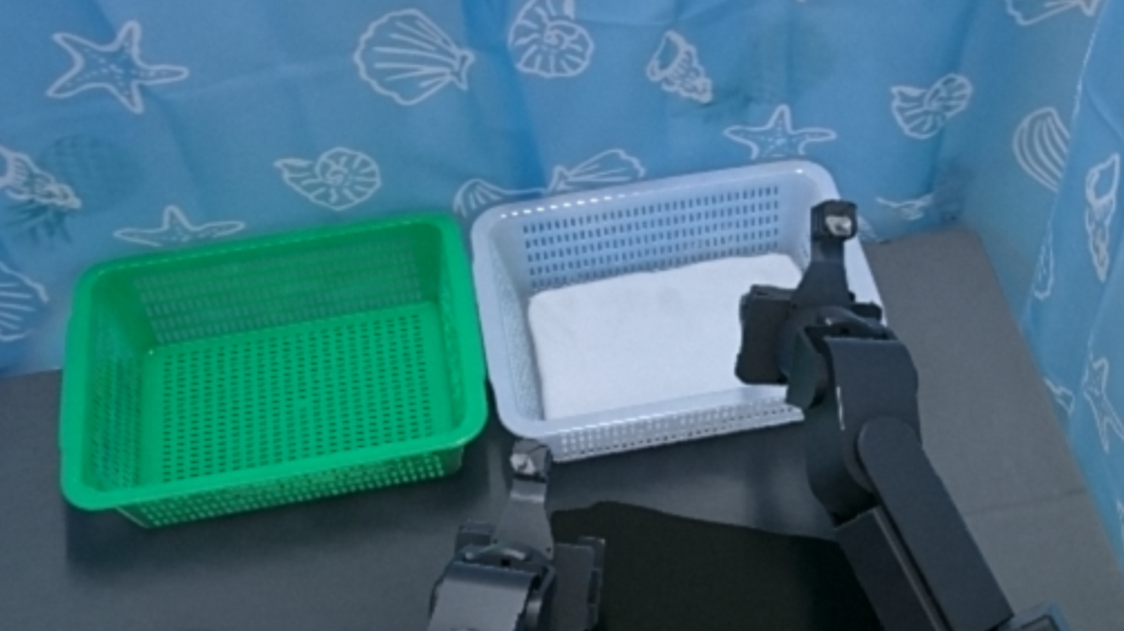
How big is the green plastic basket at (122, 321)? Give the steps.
Physical size ≈ 36.2 cm
Opposite edges: (60, 403), (481, 339)
Size in pixels = √((481 − 60)² + (403 − 339)²) = 426 px
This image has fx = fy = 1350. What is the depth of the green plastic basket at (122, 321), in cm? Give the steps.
Depth = focal length × physical size ÷ size in pixels = 1350 × 36.2 ÷ 426 = 114.7 cm
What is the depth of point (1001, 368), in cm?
127.3
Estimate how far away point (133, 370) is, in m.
1.273
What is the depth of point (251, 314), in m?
1.305
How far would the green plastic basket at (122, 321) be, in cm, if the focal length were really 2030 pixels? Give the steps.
Depth = focal length × physical size ÷ size in pixels = 2030 × 36.2 ÷ 426 = 172.5 cm
